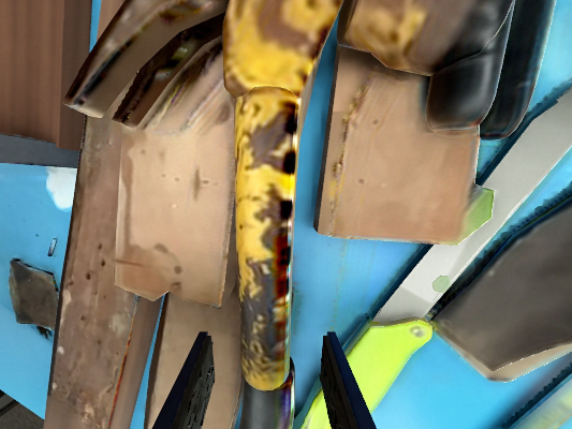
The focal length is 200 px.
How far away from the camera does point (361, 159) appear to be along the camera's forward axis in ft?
0.334

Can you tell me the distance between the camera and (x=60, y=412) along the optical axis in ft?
0.462

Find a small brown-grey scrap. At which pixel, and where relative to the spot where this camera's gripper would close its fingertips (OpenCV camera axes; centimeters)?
(23, 281), offset (-22.4, -0.8, 6.6)

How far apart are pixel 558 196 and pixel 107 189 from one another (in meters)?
0.243

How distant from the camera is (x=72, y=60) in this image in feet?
0.408

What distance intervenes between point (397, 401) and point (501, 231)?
119 mm

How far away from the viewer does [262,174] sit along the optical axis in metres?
0.069

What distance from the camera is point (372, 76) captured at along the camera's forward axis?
96mm

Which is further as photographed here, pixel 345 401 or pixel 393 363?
pixel 393 363

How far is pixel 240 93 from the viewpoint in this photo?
66 millimetres

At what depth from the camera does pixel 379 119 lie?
0.099 m

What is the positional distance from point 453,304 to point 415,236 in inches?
1.88

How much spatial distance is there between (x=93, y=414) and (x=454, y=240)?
25.9 cm

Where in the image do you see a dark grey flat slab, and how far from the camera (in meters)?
[545,313], 0.107 meters

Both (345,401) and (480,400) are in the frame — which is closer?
(345,401)

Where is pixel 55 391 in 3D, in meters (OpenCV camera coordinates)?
(-0.176, 0.134, 0.139)

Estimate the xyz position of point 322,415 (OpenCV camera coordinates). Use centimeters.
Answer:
(2.1, 12.4, 12.6)

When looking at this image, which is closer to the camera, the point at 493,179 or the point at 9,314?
the point at 493,179

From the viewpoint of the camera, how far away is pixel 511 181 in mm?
107
